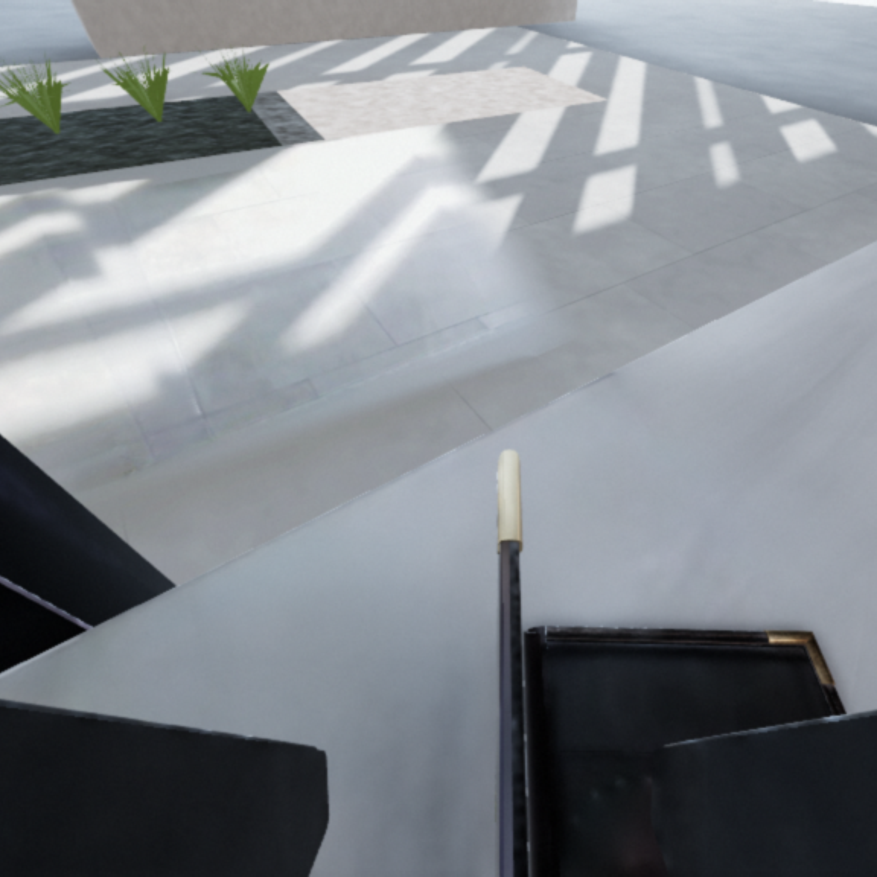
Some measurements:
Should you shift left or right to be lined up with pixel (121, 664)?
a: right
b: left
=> b
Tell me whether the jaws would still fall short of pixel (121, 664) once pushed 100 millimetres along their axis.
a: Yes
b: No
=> a
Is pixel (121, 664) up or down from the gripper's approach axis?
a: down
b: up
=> a
